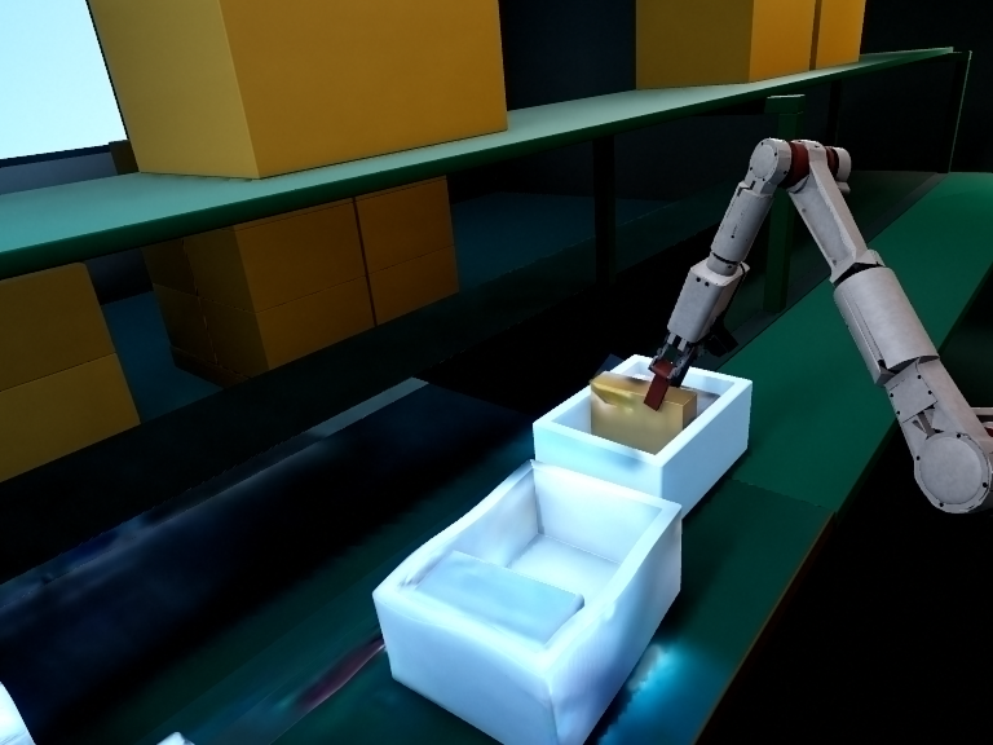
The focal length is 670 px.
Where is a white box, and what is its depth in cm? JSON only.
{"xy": [578, 527], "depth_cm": 77.8}
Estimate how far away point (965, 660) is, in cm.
149.6
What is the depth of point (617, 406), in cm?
91.9
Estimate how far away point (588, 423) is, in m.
0.963
